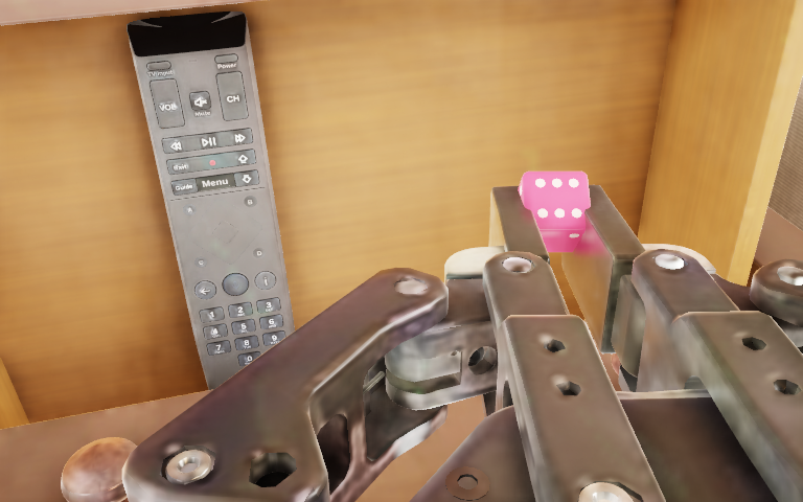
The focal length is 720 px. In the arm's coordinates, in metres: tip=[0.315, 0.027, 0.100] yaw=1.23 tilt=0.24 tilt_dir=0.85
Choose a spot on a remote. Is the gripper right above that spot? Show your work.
Remote: at (211, 181)
Going straight down, the gripper lands at: (385, 30)
Offset right in the picture ≈ -0.081 m
Offset up in the picture ≈ -0.050 m
Picture right, in the arm's axes = (cos(yaw), sin(yaw)) = (cos(1.23), sin(1.23)) = (0.334, 0.942)
Picture up, in the arm's axes = (-sin(yaw), cos(yaw)) = (-0.942, 0.334)
Move = offset right × picture right + offset up × picture up = -0.081 × (0.334, 0.942) + (-0.050) × (-0.942, 0.334) = (0.020, -0.093) m
Goal = tip + move = (0.315, 0.027) + (0.020, -0.093) = (0.335, -0.066) m
Length of the move = √(0.020² + (-0.093)²) = 0.095 m
Lined up (within 0.02 m)? 0.095 ≥ 0.02, so no
